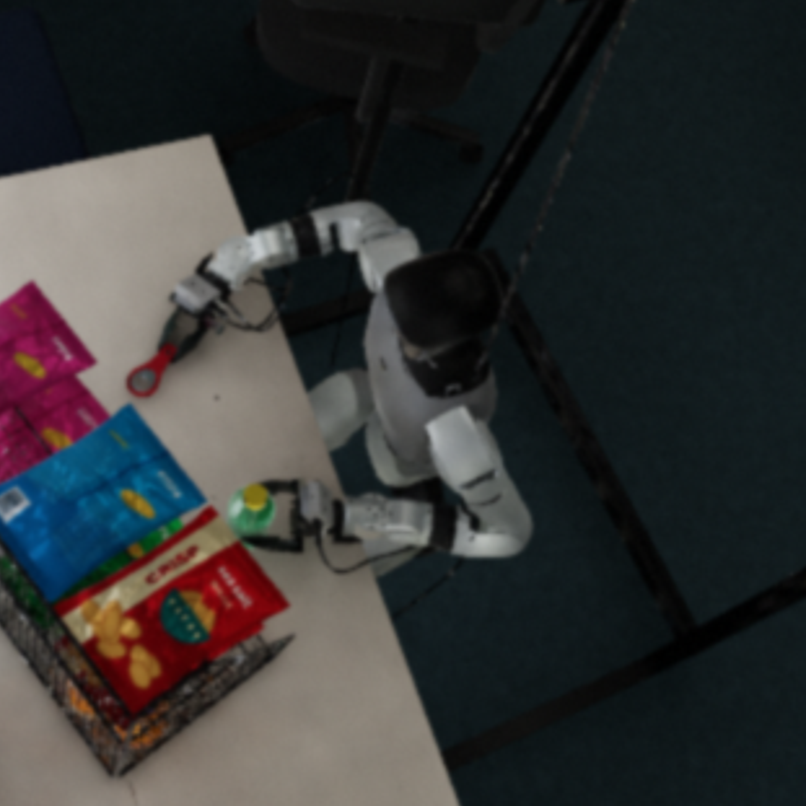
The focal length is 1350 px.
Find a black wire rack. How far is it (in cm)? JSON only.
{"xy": [125, 752], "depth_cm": 158.8}
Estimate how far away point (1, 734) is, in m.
1.76
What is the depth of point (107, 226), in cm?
207.3
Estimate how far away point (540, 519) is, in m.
2.86
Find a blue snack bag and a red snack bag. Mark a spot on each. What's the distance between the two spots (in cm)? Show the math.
Blue snack bag: at (42, 524), depth ≈ 147.4 cm
Red snack bag: at (200, 566), depth ≈ 148.2 cm
Offset across the image ≈ 17.8 cm
Depth offset = 148.2 - 147.4 = 0.8 cm
Total distance = √(offset across the image² + depth offset²) = √(17.8² + 0.8²) = 17.8 cm
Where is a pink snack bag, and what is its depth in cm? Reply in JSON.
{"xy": [1, 379], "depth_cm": 152.4}
